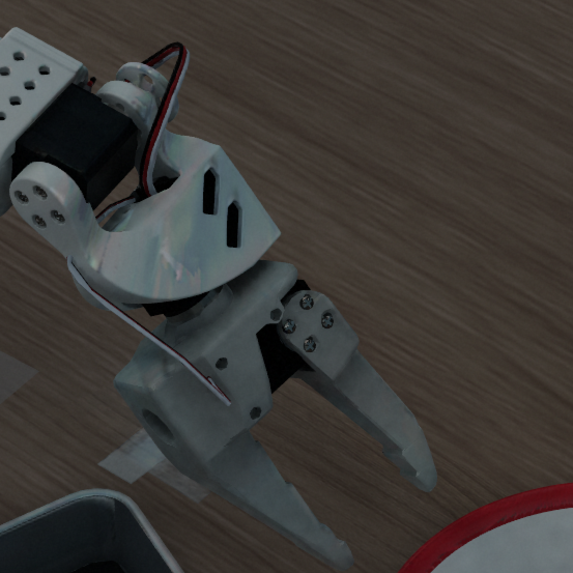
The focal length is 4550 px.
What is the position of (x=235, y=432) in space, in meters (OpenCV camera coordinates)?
(-0.016, 0.047, 1.469)

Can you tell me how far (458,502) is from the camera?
1.625 metres

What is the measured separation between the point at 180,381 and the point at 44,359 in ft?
0.840

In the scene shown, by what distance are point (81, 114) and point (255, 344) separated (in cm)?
9.3

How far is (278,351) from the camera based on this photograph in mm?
1480

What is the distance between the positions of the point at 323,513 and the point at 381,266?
0.130 metres

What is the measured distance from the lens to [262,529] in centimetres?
162.9

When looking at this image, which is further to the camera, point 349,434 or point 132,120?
point 349,434

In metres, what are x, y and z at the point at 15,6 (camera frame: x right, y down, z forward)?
(-0.111, -0.115, 1.871)

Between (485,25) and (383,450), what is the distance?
0.341 metres

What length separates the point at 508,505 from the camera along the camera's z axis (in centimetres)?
157.2

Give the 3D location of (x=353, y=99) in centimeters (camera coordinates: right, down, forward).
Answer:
(2.7, -7.4, 179.8)

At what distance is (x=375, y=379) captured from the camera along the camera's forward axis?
1504 mm

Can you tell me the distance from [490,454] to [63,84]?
0.862ft

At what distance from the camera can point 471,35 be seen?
1.817 meters

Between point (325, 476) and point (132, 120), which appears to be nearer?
point (132, 120)

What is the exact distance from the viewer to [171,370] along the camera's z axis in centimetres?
146.1

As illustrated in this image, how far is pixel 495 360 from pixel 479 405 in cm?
2.4

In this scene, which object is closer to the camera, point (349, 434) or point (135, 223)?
point (135, 223)

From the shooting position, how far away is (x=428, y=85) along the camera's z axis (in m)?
1.798

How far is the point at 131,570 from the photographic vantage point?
1617 millimetres
